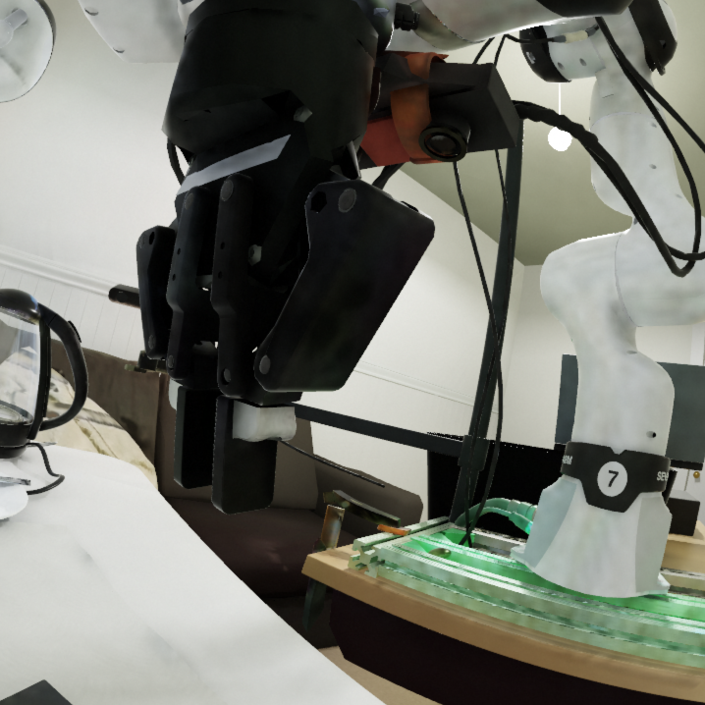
### What is the Euclidean distance between the glass kettle at column 11, row 392 and the spot at column 79, row 677 in m? Leave out the unit.
0.414

### Could you figure out which of the spot at column 79, row 677 and the floor lamp at column 2, row 66 is farther away?
floor lamp at column 2, row 66

### What depth would a depth sensor at the camera report for the glass kettle at column 11, row 392 in m? Leave out the unit.
0.440

